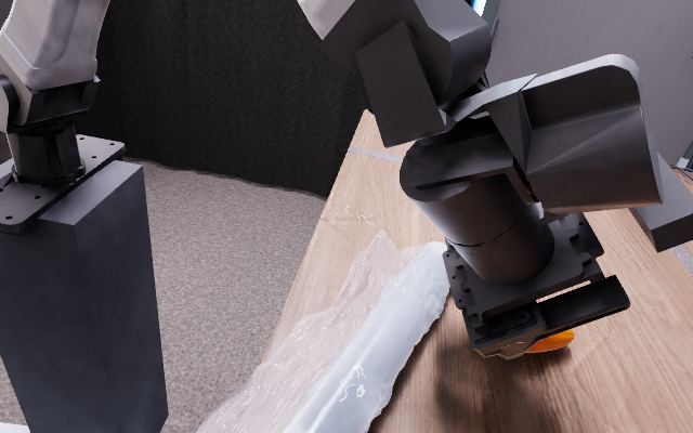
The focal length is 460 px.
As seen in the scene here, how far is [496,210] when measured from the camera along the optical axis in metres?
0.245

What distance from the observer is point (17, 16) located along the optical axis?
382mm

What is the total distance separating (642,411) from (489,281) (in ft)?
0.623

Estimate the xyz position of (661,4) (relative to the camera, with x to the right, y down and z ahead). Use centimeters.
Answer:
(119.9, -80.7, 174.8)

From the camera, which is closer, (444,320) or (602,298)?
(602,298)

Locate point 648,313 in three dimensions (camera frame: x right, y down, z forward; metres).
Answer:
(0.312, 0.100, 0.474)

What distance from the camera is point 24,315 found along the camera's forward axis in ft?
1.781

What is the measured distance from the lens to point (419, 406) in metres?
0.341

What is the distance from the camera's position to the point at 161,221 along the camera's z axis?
78.96 inches

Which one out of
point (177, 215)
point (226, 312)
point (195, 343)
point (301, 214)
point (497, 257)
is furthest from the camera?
point (301, 214)

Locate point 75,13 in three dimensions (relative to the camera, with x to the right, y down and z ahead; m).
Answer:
(-0.216, -0.162, 0.365)

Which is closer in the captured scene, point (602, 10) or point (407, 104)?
point (407, 104)

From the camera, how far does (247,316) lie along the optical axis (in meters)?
1.617

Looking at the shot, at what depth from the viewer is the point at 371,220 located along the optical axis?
1.791 ft

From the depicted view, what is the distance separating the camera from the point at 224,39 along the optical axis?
6.596 ft

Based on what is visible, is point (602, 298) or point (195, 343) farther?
point (195, 343)

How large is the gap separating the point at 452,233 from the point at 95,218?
40.6 cm

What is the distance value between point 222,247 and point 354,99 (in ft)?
2.856

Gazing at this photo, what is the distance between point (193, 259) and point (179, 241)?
13.2 cm

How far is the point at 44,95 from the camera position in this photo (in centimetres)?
42.9

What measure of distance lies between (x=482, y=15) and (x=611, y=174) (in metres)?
1.877

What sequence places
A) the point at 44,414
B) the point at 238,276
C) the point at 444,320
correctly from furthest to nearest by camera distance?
the point at 238,276
the point at 44,414
the point at 444,320

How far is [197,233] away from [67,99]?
157.8 centimetres
